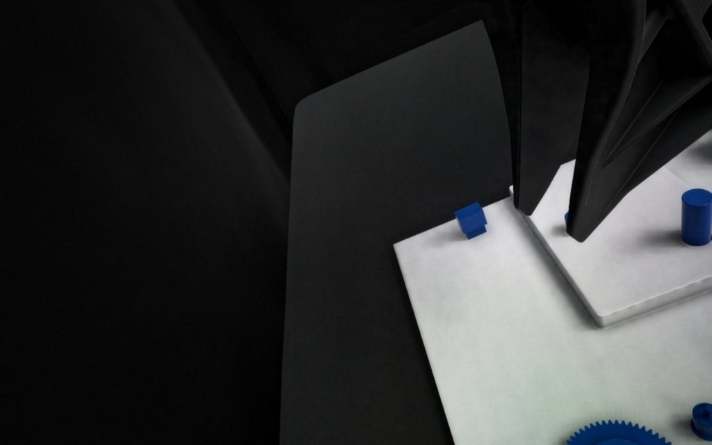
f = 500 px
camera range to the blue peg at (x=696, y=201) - 30 cm
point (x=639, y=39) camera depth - 16 cm
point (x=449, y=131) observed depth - 56 cm
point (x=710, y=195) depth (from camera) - 30 cm
